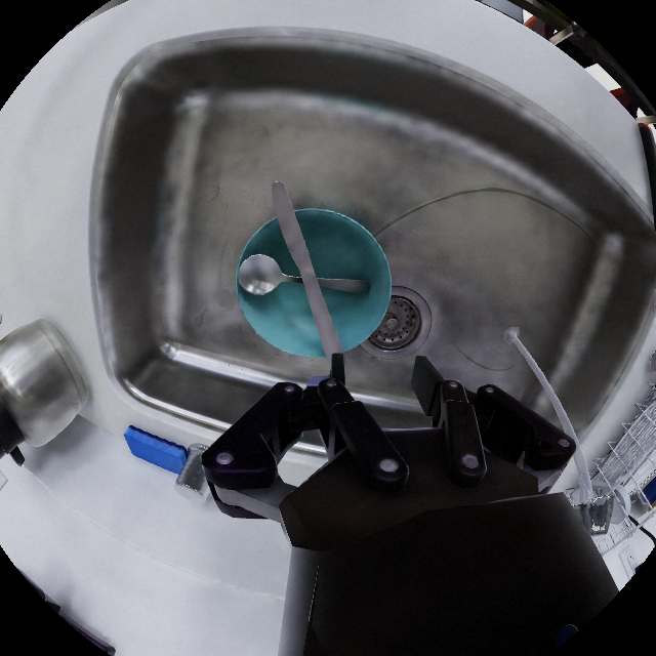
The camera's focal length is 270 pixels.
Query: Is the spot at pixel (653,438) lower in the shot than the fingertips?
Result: Yes
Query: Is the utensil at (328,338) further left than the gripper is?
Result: Yes
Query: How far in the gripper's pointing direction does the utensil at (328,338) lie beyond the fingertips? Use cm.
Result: Roughly 13.3 centimeters
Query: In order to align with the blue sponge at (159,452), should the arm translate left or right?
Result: Left
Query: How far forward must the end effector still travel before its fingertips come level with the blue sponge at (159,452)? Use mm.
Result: Roughly 64 millimeters
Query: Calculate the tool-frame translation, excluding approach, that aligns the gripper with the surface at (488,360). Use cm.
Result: Right 22.0 centimeters; down 9.2 centimeters
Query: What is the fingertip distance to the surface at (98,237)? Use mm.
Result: Roughly 312 millimeters
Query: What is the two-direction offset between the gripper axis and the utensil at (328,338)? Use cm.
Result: Left 3.6 centimeters; down 3.0 centimeters
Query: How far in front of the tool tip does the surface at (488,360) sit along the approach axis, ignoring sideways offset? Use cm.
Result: Roughly 20.4 centimeters
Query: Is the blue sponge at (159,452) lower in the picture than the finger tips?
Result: Yes
